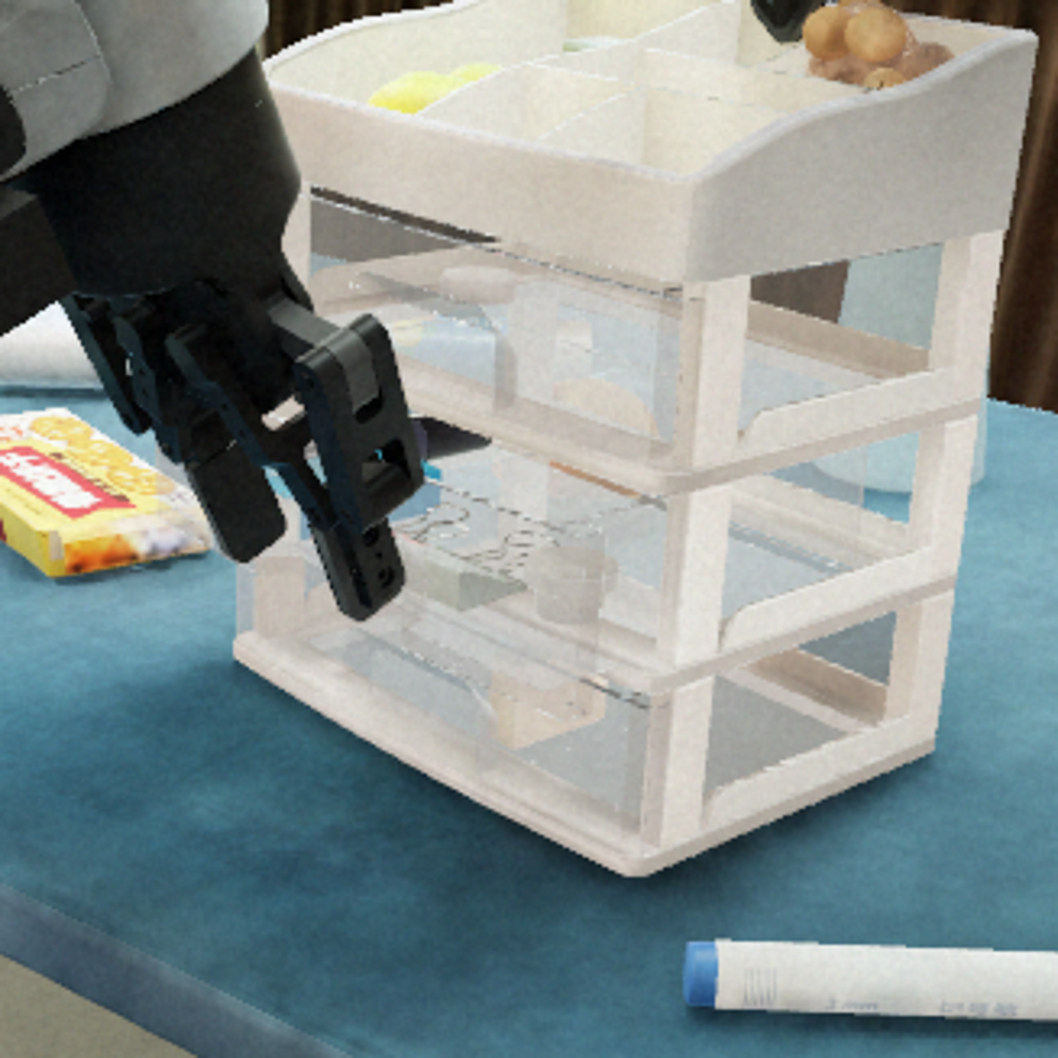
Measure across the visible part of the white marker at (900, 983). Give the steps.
Physical size ≈ 1.8 cm
Edge pixels: (899, 1015), (902, 948)
Apparent size = sqrt((902 - 899)^2 + (1015 - 948)^2) = 67 px
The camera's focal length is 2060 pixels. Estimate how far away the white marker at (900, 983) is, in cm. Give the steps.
Depth = focal length * physical size / apparent size = 2060 * 1.8 / 67 = 55.3 cm
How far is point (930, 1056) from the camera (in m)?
0.545
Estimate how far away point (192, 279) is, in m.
0.534
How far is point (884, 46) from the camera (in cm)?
61.4
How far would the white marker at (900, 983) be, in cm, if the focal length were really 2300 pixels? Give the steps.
Depth = focal length * physical size / apparent size = 2300 * 1.8 / 67 = 61.8 cm
